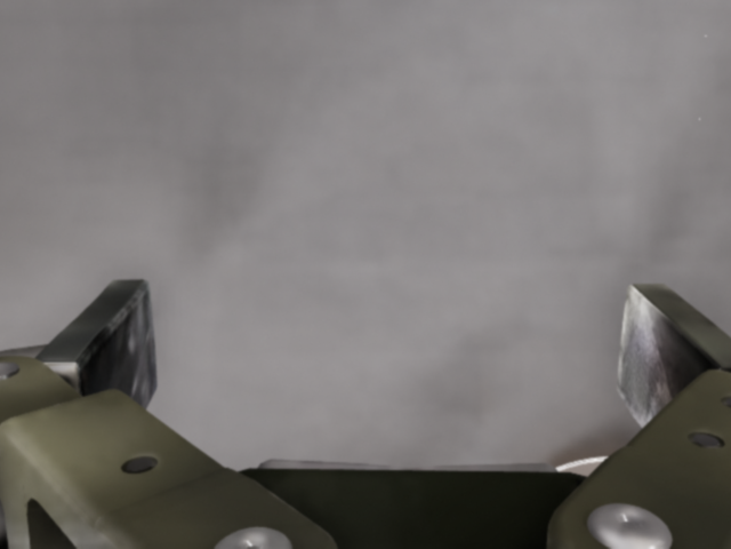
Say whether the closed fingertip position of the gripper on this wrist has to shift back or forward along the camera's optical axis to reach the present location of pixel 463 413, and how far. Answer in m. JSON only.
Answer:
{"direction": "forward", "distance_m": 0.020}

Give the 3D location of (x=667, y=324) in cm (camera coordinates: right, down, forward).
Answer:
(4.7, 0.8, 11.7)

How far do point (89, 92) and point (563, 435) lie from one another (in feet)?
0.413

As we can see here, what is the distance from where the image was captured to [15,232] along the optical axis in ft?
0.526

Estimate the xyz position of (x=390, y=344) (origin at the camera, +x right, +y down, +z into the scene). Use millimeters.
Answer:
(5, 15, 166)

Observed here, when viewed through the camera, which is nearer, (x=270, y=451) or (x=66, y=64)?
(x=66, y=64)

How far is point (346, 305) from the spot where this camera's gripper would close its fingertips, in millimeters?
15

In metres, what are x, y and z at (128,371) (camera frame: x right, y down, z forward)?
(-0.038, 0.016, 0.122)

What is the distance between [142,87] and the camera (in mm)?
151

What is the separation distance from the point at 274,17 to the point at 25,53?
0.050 metres

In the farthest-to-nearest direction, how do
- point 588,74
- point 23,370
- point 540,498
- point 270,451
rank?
point 270,451, point 588,74, point 23,370, point 540,498

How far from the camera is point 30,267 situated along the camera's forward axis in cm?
16.2

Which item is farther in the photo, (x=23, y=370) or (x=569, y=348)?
(x=569, y=348)

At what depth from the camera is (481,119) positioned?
15.2cm

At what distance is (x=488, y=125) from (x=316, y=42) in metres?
0.038

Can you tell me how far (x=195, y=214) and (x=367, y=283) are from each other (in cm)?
3.9

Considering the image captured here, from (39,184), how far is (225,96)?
0.143ft

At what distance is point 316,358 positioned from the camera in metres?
0.167

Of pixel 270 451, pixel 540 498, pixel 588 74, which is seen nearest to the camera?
pixel 540 498

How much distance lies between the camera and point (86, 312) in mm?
118

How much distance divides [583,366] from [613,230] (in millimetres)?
31

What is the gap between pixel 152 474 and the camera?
6.2 centimetres

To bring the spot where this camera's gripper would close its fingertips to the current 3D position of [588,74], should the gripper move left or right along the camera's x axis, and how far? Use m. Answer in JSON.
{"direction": "right", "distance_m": 0.040}

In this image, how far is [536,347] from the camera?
0.166 metres

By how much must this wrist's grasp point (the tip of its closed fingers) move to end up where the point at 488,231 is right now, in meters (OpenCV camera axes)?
(0.021, -0.016, 0.008)

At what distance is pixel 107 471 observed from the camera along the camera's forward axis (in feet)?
0.204
